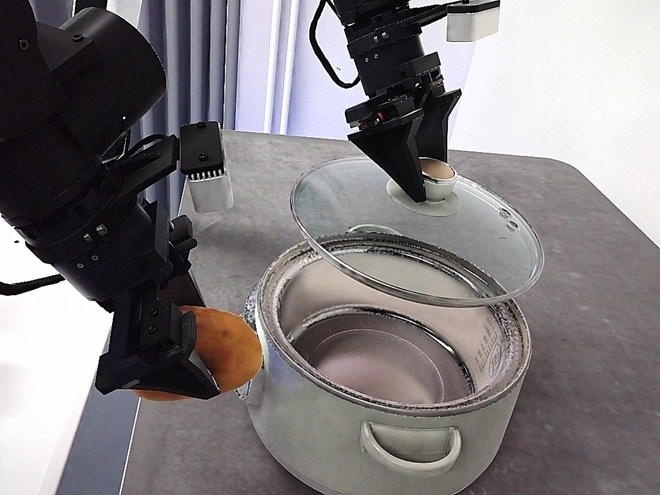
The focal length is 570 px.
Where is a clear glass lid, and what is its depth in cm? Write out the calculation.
Location: (440, 237)
Edges: (292, 187), (541, 270)
Apparent size = sqrt((541 - 292)^2 + (270 - 187)^2) = 262 px
Physical size ≈ 23.0 cm
Depth = focal length * physical size / apparent size = 570 * 23.0 / 262 = 50.0 cm
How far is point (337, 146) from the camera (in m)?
1.11
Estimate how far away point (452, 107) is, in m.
0.51
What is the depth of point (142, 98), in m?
0.32
